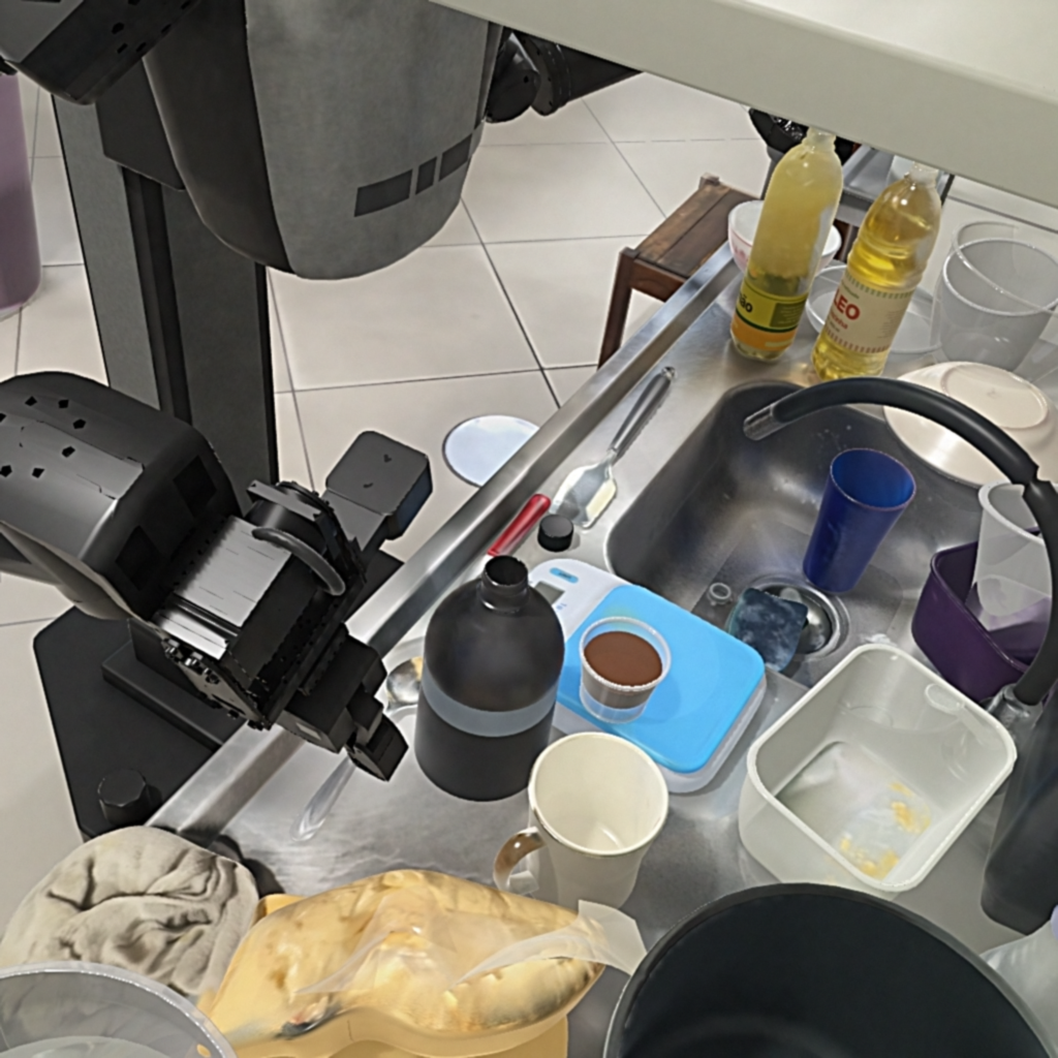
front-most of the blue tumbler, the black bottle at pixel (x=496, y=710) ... the black bottle
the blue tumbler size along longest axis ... 15.1 cm
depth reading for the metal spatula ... 98.5 cm
